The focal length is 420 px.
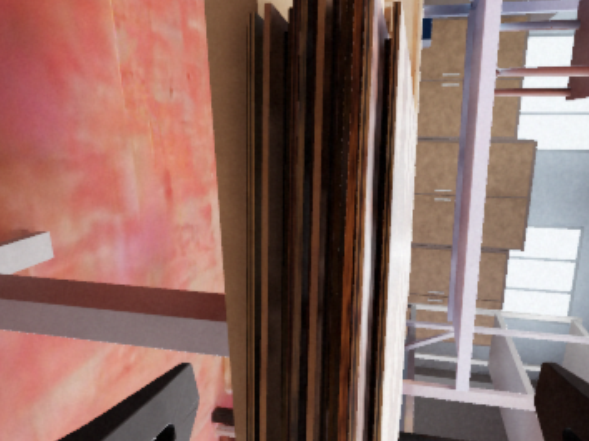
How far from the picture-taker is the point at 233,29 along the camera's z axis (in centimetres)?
19.1

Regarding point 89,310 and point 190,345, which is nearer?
point 190,345

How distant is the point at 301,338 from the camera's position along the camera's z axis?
0.517 feet

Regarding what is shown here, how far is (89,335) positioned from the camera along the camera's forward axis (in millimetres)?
600

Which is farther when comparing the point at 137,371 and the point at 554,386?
the point at 137,371

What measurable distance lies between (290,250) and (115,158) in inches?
46.18

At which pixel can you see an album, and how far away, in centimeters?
(345, 322), 13.4 centimeters

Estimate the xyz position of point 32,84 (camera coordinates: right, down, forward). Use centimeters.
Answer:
(-54.7, -28.7, 96.9)

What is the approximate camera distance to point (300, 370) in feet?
0.518

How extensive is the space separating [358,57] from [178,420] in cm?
11.1

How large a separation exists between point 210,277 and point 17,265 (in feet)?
2.961

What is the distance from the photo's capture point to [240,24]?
0.621 feet

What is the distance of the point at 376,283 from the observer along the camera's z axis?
0.507 ft

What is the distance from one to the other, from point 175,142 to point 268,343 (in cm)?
140.1

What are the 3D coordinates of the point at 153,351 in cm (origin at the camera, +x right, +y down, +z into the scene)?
(-44.2, 44.0, 141.7)

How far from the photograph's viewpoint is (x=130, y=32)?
1.254 m

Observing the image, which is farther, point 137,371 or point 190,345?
point 137,371

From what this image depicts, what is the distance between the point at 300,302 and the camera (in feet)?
0.508
